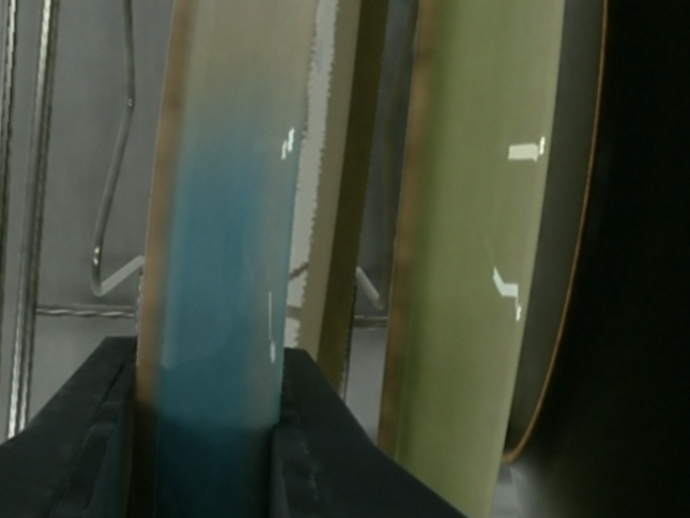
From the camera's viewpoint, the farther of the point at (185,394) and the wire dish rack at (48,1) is the wire dish rack at (48,1).
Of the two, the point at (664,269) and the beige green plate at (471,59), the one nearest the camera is the beige green plate at (471,59).
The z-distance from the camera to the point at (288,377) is 13.1 centimetres.
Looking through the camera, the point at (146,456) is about 12.4 centimetres away.
